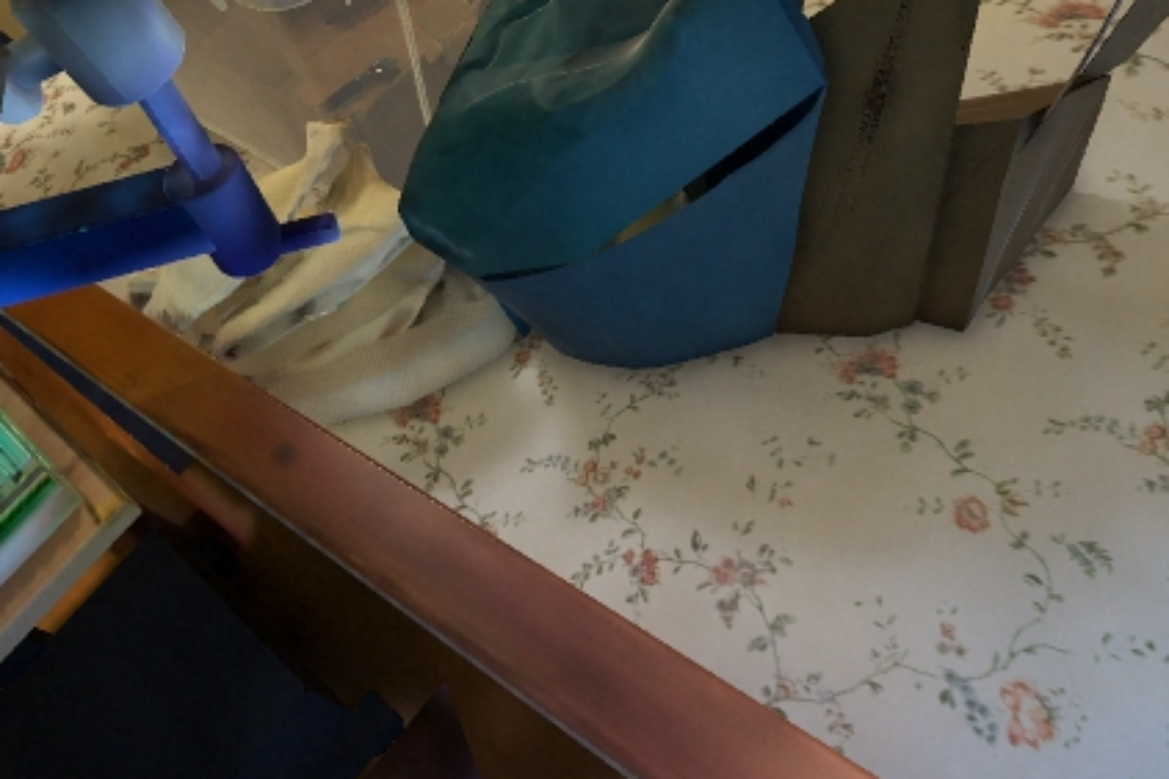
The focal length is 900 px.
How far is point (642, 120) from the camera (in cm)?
45.4
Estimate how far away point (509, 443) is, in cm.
68.8
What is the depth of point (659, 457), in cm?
63.1
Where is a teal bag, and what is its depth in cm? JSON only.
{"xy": [822, 139], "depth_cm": 49.6}
